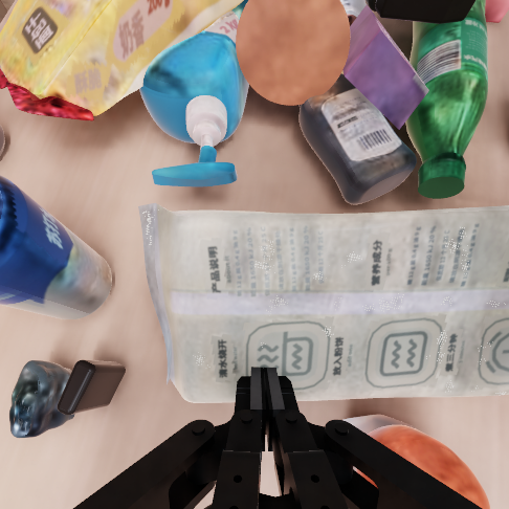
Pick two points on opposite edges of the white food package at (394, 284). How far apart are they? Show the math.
Actual size ≈ 9.7 cm
Opposite edges: (394, 211), (395, 396)
Apparent size = √((395 − 394)² + (396 − 211)²) = 185 px
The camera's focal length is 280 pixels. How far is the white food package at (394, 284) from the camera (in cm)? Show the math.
Depth = focal length × actual size ÷ apparent size = 280 × 9.7 ÷ 185 = 14.7 cm
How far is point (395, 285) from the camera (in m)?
0.14
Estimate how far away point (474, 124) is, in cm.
22.5
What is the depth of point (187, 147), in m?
0.28
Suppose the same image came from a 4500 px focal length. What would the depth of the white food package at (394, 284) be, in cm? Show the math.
Depth = focal length × actual size ÷ apparent size = 4500 × 9.7 ÷ 185 = 235.9 cm
